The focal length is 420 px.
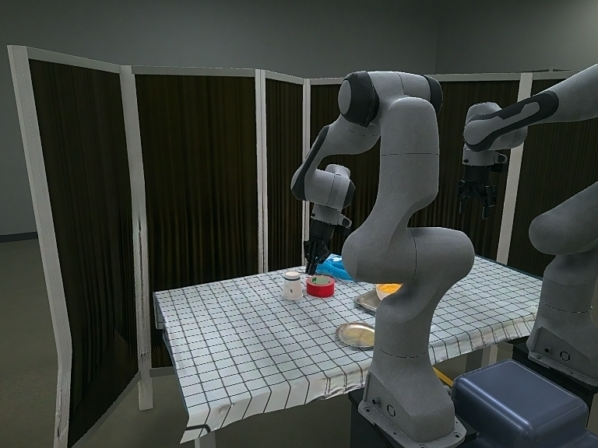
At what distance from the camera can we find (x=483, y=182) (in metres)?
1.253

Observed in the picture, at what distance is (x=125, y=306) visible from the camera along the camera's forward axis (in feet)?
5.512

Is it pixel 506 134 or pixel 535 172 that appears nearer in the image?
pixel 506 134

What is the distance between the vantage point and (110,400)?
1.644 meters

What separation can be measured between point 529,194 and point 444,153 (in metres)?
0.413

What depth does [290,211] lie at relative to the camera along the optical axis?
2.140m

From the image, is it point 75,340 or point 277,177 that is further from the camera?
point 277,177

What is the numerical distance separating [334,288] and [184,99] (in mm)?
914

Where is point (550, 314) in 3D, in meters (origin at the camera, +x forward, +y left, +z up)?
(1.042, -0.625, -0.225)

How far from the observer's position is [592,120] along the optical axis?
170.4cm

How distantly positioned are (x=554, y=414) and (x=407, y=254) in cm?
46.0

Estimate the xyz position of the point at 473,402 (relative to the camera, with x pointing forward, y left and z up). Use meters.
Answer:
(0.913, -0.378, -0.388)

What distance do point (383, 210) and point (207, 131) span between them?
108.4cm

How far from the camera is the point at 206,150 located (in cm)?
168.8

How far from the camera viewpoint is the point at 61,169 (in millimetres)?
1249

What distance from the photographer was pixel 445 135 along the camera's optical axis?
1.944 metres

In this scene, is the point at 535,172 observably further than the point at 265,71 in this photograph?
Yes
